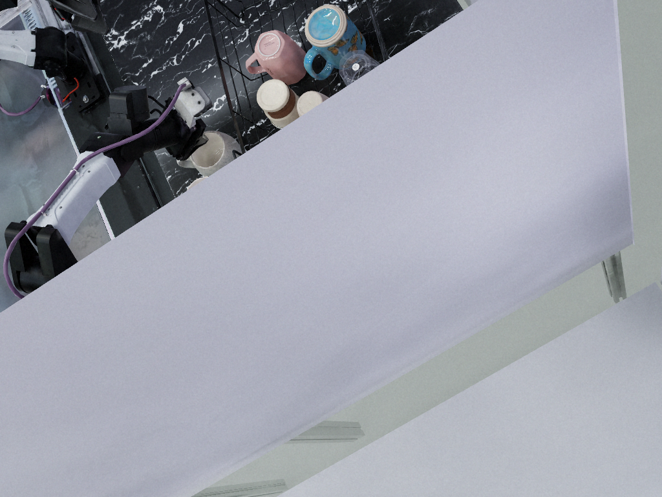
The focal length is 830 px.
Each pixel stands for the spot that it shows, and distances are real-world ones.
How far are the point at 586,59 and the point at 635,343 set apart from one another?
2.567 feet

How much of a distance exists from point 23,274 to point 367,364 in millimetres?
581

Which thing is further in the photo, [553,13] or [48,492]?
[48,492]

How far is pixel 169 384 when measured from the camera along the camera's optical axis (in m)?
1.027

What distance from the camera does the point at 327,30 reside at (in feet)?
5.112

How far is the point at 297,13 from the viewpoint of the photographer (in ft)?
5.745

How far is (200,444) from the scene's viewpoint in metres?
1.377

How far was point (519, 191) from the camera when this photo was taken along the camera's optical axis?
980 millimetres

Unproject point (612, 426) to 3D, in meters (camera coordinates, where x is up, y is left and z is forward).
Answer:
(-0.294, -0.467, 1.382)

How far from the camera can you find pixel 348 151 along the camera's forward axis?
69.6cm

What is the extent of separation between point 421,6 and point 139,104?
1.949 ft

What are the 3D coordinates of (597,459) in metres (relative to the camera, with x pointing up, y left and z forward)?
(-0.349, -0.441, 1.380)

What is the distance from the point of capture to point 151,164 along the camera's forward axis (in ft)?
5.956

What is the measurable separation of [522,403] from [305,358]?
45.2cm

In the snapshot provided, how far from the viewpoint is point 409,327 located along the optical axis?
4.329 feet

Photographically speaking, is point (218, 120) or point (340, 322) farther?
point (218, 120)

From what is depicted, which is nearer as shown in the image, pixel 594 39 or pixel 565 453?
pixel 594 39
